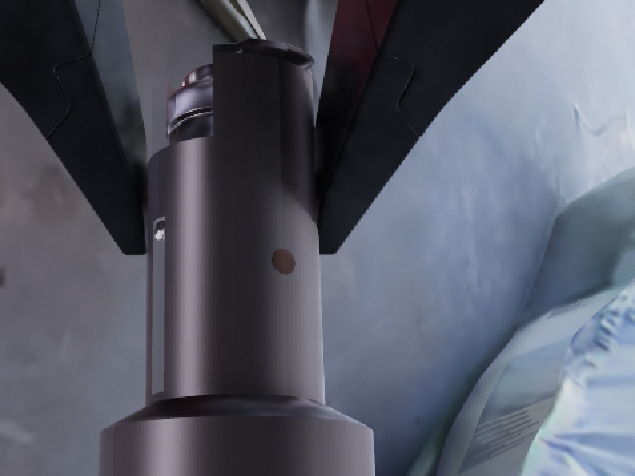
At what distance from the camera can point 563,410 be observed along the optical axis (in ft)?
1.977

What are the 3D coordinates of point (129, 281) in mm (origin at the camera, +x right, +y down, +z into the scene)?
(-77, 18, 473)

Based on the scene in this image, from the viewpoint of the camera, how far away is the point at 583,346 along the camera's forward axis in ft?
2.215

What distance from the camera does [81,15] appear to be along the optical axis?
14.6cm

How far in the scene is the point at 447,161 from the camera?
2.383 ft

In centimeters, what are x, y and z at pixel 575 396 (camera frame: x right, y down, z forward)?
(13.2, 8.2, 62.2)

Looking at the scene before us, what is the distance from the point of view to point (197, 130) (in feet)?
0.617

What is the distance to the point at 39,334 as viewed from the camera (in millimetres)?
424

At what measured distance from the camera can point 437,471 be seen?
0.642 m

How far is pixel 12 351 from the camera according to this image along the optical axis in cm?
41.2

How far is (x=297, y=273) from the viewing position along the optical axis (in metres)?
0.182

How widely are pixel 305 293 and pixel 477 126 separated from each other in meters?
0.602

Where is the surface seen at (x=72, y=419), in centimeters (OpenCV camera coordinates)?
(-9.1, 6.8, 43.0)
